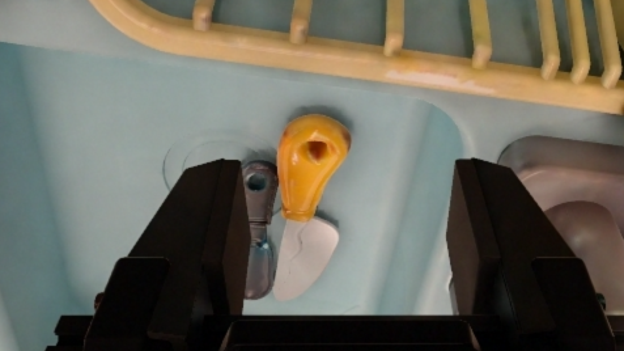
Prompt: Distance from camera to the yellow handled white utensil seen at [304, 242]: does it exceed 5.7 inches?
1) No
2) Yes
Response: 2

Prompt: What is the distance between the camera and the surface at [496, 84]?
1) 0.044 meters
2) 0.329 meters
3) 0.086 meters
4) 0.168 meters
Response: 4

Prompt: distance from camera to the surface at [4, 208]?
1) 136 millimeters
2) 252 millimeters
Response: 2

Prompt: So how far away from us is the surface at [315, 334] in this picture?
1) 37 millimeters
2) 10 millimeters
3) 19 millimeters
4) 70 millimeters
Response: 4

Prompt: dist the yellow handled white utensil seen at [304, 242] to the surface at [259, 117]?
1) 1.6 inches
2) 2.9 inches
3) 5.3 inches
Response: 2

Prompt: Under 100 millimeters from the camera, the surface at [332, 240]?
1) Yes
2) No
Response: 2

